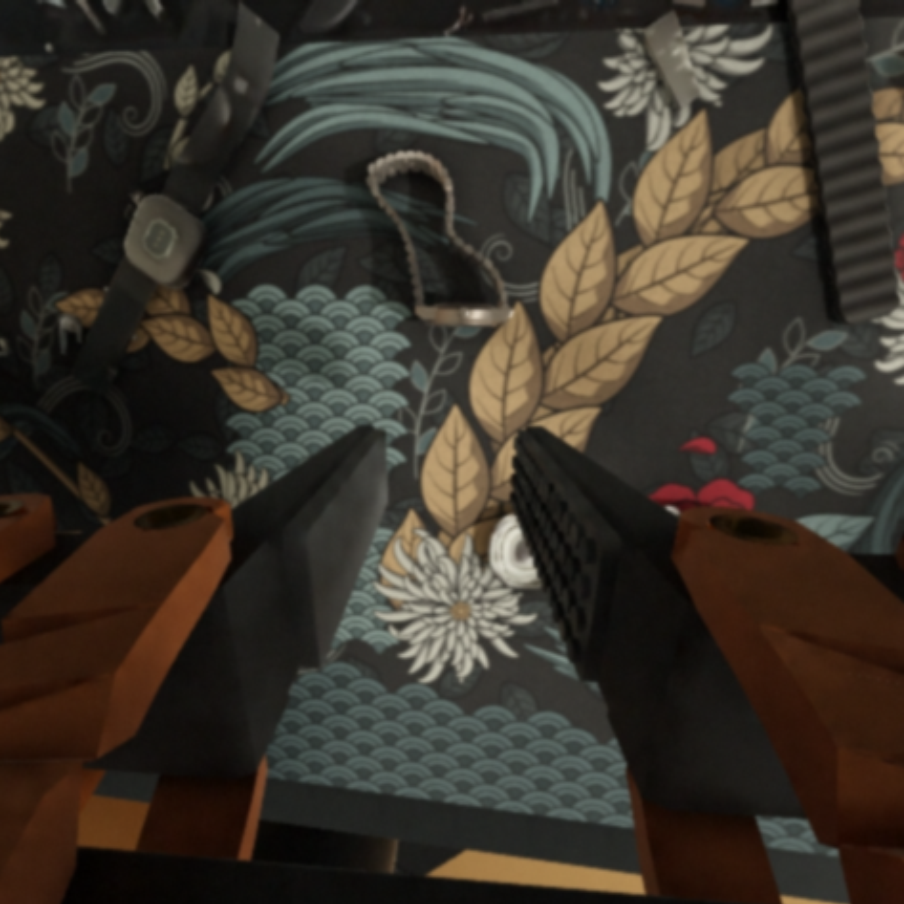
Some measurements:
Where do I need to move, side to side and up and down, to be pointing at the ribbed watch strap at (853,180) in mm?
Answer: Right by 149 millimeters, up by 88 millimeters.
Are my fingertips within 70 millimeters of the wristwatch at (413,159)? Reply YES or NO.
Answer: NO.
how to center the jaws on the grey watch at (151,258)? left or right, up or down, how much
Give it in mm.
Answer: Left by 133 millimeters, up by 66 millimeters.
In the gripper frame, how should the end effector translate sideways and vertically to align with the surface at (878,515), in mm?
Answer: Right by 180 millimeters, down by 37 millimeters.
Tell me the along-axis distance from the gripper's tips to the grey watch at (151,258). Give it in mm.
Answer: 94 millimeters.
